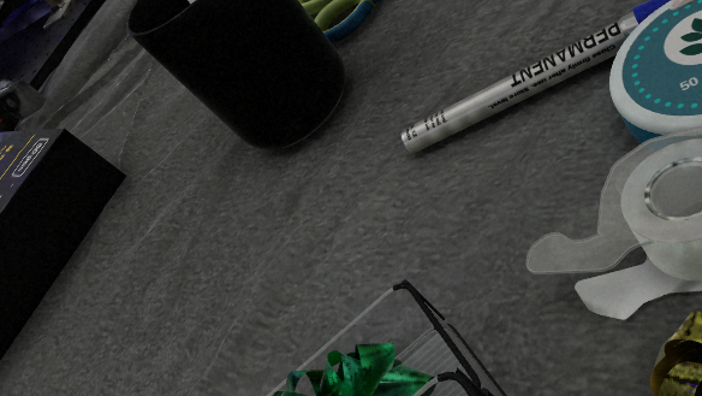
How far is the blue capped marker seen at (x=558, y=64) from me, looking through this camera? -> Approx. 35.3 centimeters
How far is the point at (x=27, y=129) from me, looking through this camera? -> Approx. 74.6 centimeters
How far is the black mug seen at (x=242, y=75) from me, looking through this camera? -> Approx. 42.1 centimeters
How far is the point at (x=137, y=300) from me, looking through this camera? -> Approx. 46.1 centimeters
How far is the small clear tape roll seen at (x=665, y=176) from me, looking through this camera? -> Approx. 26.9 centimeters
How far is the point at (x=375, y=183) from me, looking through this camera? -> Approx. 39.6 centimeters
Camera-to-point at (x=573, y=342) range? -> Approx. 27.7 centimeters
